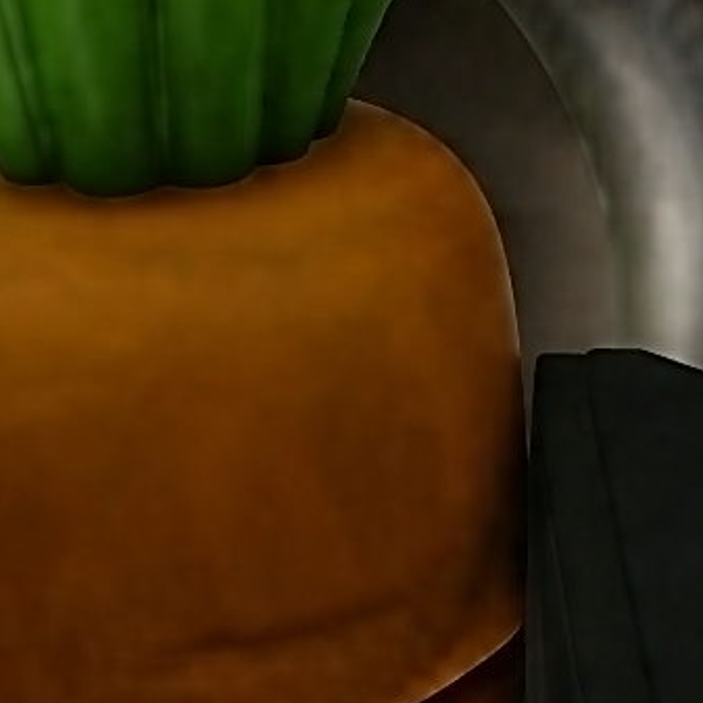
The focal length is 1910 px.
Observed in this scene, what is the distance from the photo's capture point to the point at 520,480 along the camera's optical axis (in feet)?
0.32

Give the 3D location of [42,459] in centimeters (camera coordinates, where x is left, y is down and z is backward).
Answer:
(1.4, 0.5, -8.5)

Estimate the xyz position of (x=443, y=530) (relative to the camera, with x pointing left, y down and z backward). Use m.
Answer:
(-0.004, 0.008, -0.091)

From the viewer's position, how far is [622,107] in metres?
0.15

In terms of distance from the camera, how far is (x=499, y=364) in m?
0.10

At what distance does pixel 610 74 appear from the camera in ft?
0.48

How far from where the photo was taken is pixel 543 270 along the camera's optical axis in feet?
0.49

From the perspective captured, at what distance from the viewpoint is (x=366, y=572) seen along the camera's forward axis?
89 millimetres

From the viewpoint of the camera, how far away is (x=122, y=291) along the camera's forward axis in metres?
0.08

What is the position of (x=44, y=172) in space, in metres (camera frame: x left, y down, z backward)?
(0.014, -0.008, -0.089)

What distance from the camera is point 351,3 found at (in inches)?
3.56

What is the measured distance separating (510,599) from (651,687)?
0.067ft

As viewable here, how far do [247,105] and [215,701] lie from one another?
0.03 metres

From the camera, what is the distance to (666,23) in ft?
0.47
